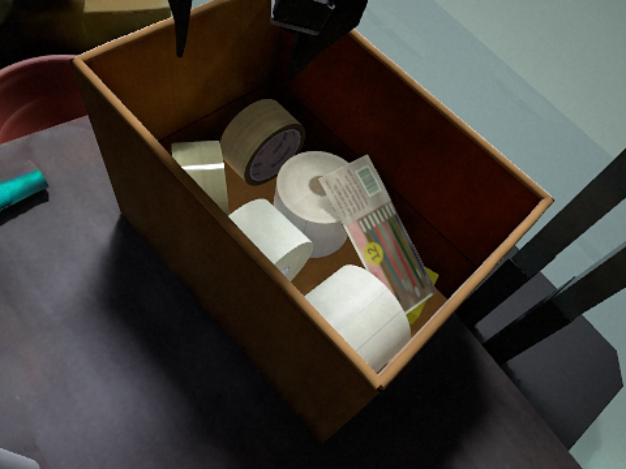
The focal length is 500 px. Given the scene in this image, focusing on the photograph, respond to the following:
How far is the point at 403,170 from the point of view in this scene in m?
0.529

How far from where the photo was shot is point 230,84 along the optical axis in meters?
0.563

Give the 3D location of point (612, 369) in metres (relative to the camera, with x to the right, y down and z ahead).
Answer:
(0.717, 0.324, 1.156)

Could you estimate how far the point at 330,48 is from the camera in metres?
0.511

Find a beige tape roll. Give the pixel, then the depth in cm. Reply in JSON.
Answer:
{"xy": [257, 147], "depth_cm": 56.5}

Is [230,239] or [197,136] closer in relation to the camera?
[230,239]

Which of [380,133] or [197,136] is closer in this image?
[380,133]

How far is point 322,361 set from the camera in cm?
35.9

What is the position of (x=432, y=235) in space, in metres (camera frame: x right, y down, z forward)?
(0.133, 0.001, 0.553)

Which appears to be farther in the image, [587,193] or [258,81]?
[587,193]

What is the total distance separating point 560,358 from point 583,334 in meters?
0.104

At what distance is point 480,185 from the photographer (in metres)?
0.458

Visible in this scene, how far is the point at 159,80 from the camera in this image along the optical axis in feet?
1.585

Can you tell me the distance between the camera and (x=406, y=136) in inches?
19.57

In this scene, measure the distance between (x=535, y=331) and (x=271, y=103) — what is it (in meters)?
0.627

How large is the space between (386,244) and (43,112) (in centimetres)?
69.1

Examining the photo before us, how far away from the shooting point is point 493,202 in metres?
0.457

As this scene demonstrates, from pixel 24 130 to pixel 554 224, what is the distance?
0.885 metres
